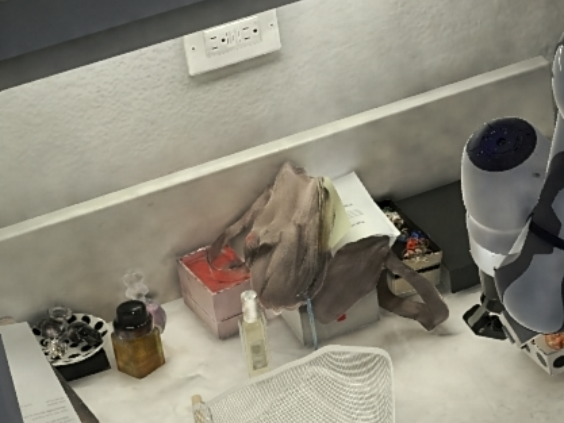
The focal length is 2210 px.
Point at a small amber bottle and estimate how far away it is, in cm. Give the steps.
Pixel: (139, 365)
Endpoints: (115, 357), (162, 348)
Apparent size = √((162 - 115)² + (357 - 348)²) = 48 px
True size ≈ 5.4 cm
Depth = focal length · true size / apparent size = 2210 · 5.4 / 48 = 248.6 cm
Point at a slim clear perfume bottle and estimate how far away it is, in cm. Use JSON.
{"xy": [261, 357], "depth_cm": 244.5}
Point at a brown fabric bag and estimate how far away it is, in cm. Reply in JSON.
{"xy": [311, 275], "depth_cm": 245.9}
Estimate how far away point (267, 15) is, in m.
2.512
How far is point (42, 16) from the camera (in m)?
2.024
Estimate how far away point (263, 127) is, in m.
2.590
